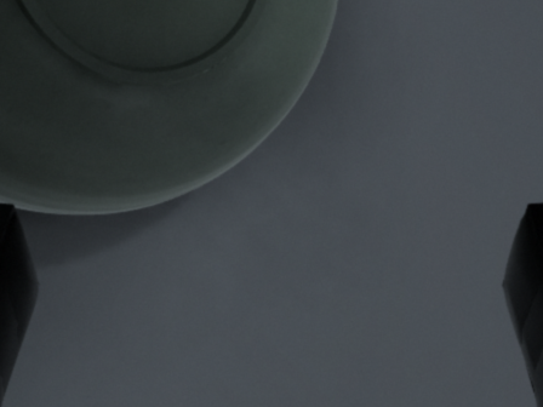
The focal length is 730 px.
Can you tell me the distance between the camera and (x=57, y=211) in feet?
0.584

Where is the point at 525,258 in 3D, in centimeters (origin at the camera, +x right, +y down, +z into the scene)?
(3.8, 0.8, 10.8)

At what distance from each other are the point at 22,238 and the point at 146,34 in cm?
5.0

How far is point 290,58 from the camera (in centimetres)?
16.6

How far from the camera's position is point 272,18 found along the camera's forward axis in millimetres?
156

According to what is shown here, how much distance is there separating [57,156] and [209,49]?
0.038 meters

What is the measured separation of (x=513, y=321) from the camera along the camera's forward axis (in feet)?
0.378

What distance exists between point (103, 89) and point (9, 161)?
0.026 metres

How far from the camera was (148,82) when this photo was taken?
14.3cm

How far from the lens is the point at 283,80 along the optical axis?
6.61 inches

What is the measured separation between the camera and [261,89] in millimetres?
164

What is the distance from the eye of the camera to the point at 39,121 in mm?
144

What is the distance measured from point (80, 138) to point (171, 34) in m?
0.028

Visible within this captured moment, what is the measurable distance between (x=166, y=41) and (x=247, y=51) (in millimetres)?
19

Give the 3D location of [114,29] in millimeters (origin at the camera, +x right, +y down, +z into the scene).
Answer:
(-30, -33, 140)

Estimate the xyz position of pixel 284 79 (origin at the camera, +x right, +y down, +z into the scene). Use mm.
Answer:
(3, -29, 168)

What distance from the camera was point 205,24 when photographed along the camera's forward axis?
0.485 feet
